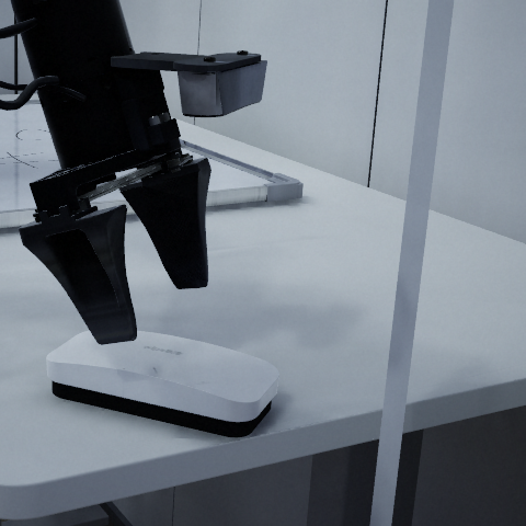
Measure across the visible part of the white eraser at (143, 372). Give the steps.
Physical size ≈ 13.0 cm
Opposite edges: (52, 351), (271, 402)
Apparent size = √((271 − 52)² + (402 − 351)²) = 225 px
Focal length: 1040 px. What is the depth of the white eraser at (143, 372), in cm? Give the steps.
Distance from the camera = focal length × physical size ÷ apparent size = 1040 × 13.0 ÷ 225 = 60.1 cm
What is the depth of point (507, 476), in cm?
101.0
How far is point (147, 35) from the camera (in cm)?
159.1
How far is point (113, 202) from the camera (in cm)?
96.5
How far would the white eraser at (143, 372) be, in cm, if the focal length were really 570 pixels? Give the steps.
Distance from the camera = focal length × physical size ÷ apparent size = 570 × 13.0 ÷ 225 = 32.9 cm
